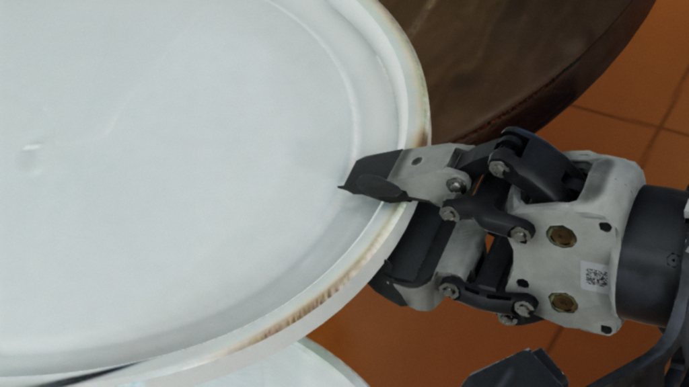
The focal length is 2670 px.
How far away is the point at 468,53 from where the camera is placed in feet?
4.483

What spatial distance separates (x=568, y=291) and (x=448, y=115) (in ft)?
0.803

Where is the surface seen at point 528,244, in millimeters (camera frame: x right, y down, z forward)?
(75, 21, 1093)

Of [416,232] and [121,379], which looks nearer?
[121,379]

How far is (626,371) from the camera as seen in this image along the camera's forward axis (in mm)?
1051

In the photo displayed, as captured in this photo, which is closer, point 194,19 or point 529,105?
point 194,19

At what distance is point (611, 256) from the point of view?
1079 millimetres

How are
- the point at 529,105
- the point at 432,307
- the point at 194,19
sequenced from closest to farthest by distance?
the point at 432,307
the point at 194,19
the point at 529,105

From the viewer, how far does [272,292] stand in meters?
1.104

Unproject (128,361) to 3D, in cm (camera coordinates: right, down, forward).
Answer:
(-8.7, 6.8, 108.1)

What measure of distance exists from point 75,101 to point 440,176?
0.632ft

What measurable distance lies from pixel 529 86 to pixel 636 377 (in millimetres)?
320

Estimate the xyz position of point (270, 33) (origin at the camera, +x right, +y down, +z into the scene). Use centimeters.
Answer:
(-3.4, -7.3, 121.5)

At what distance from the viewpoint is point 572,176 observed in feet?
3.574

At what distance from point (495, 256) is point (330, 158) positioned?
8.5 centimetres

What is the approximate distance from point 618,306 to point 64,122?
0.270m

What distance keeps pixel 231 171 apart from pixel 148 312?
0.293 feet

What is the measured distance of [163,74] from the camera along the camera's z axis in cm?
120.4

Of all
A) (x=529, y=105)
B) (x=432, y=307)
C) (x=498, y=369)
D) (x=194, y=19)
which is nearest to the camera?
(x=498, y=369)

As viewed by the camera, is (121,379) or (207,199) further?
(207,199)

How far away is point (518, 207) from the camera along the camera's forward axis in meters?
1.087

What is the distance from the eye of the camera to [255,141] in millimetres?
1168

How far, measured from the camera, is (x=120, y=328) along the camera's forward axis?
1.091m
